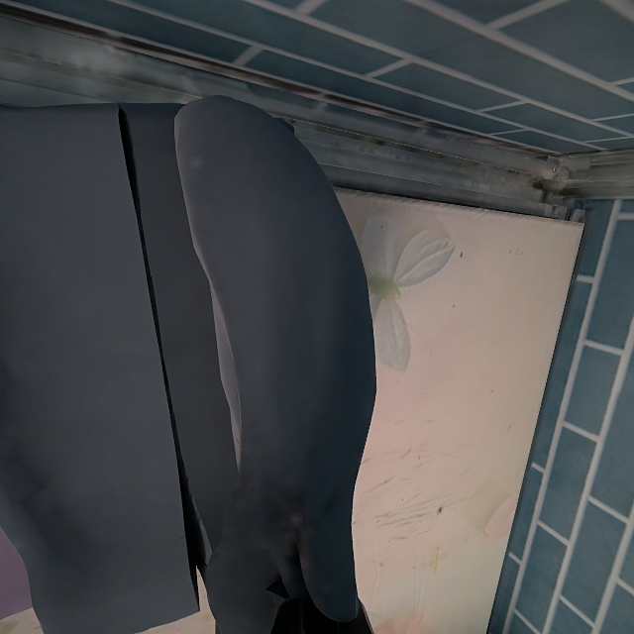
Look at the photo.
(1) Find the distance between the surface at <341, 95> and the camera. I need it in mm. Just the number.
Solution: 265
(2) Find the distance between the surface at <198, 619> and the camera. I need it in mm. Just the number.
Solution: 268
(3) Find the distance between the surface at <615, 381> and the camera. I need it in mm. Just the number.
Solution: 379
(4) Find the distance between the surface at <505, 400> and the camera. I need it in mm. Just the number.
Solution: 377
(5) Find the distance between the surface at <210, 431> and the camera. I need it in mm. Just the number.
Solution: 162
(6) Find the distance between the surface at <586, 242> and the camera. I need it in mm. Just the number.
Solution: 397
